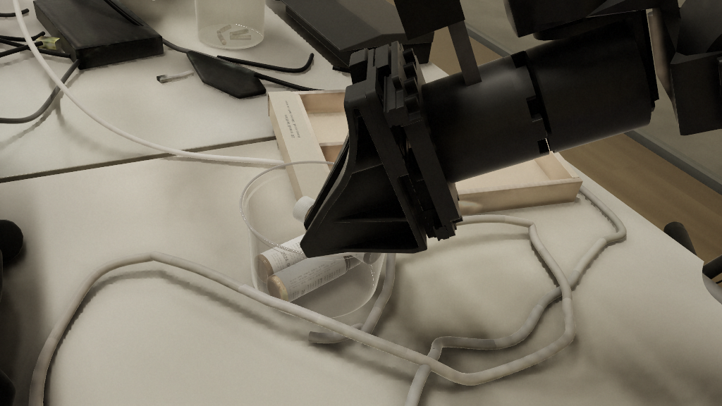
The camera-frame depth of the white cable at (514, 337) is 42.5 centimeters.
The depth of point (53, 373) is 36.9 centimeters.
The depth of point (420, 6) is 23.9 centimeters.
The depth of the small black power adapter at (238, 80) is 72.2 centimeters.
